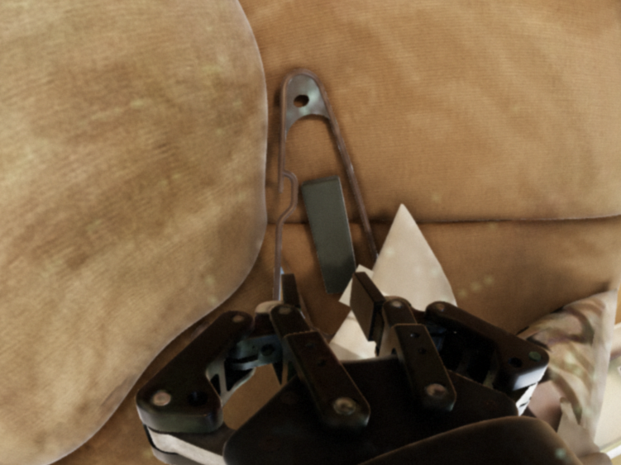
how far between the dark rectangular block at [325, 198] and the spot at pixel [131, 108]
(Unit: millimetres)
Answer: ~228 mm
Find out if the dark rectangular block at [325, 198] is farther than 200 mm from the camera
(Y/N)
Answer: Y
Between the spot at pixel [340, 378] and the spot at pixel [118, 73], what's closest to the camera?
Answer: the spot at pixel [340, 378]
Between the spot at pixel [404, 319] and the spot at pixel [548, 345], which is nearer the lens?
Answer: the spot at pixel [404, 319]
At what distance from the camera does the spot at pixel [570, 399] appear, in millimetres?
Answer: ~188 mm
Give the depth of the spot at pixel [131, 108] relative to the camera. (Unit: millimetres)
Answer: ~135 mm
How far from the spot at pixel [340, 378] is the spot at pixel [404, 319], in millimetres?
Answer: ~48 mm
